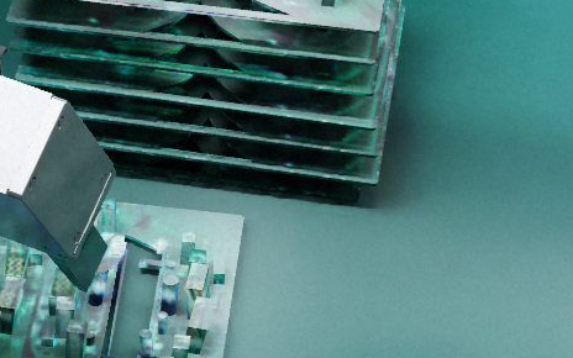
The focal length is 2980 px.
<question>Please compare point column 35, row 174 and point column 87, row 8 and say which is nearer to the camera.</question>
<answer>point column 35, row 174</answer>
<question>Report the point-to-point distance between point column 240, row 347 and point column 466, row 21.</question>
<answer>0.30 metres</answer>
<question>What is the true 3D distance from point column 569, row 11 to point column 35, row 174?</question>
<answer>0.53 metres</answer>
<question>What's the z-distance of point column 240, row 347 from the camera?</question>
<answer>1.38 metres</answer>
<question>What's the z-distance of point column 373, row 142 from the camera?</question>
<answer>1.45 metres</answer>
